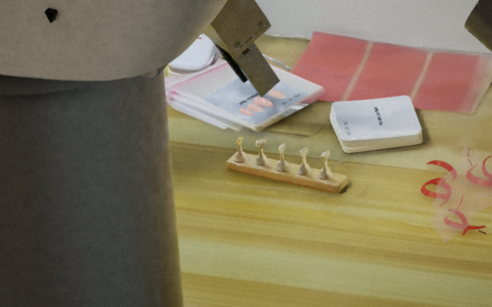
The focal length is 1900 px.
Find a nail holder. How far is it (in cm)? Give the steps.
Pixel: (239, 155)
Endpoints: (240, 136), (240, 163)
Span in the image = 163 - 136 = 27 px
Physical span ≈ 2.5 cm
Distance = focal length × physical span / span in the image = 1900 × 2.5 / 27 = 175.9 cm
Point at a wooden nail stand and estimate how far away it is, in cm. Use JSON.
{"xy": [318, 183], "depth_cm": 167.9}
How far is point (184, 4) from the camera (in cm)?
99.4
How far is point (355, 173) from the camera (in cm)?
170.7
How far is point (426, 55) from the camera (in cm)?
189.9
